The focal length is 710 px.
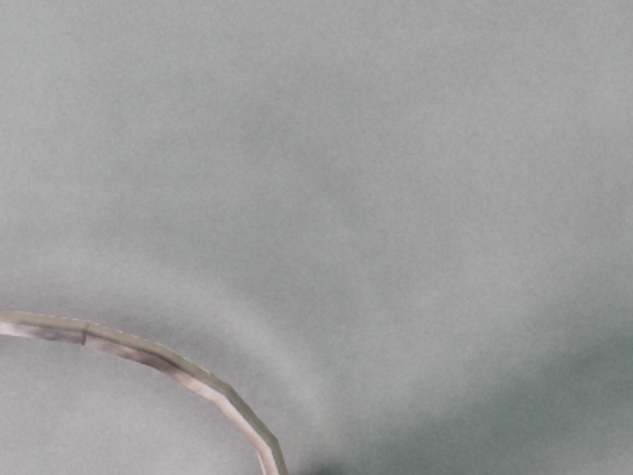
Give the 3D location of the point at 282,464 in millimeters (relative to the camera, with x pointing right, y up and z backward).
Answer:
(-4, -28, -87)

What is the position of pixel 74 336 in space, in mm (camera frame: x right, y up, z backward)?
(-28, -12, -81)

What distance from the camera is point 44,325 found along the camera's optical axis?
0.080 m

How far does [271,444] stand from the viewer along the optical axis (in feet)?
0.281

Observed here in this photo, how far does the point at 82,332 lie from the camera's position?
0.264 ft

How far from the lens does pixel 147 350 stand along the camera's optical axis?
82mm

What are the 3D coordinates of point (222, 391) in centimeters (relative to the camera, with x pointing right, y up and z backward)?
(-1.1, -1.8, -8.3)

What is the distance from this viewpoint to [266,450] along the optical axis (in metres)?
0.086

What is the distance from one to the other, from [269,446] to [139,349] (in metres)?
0.020

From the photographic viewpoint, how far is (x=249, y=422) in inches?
3.33

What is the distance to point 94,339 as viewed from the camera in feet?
0.265

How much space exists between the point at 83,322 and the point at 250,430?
0.078 ft

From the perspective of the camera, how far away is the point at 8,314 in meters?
0.080

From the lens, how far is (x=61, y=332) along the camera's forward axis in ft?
0.263

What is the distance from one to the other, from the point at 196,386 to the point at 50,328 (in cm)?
1.8
